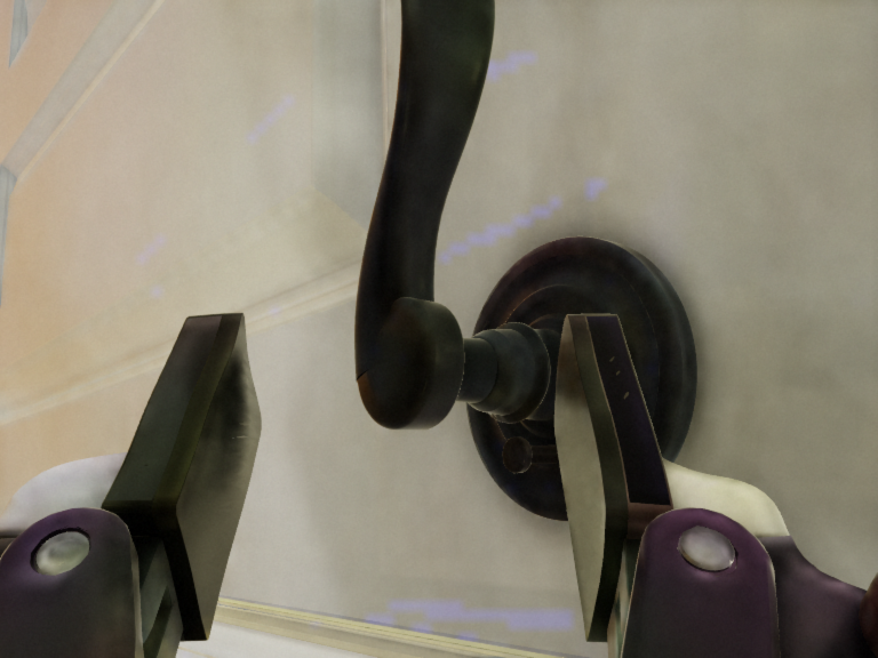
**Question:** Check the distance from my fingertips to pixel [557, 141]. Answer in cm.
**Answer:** I'd put it at 11 centimetres.

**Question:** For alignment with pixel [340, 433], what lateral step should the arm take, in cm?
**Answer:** Looks like 3 centimetres to the left.

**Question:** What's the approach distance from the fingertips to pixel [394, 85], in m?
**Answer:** Still 0.17 metres.

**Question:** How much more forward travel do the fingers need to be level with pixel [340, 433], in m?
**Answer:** Pixel [340, 433]: 0.11 metres.

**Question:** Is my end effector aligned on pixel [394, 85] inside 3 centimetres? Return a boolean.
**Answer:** true

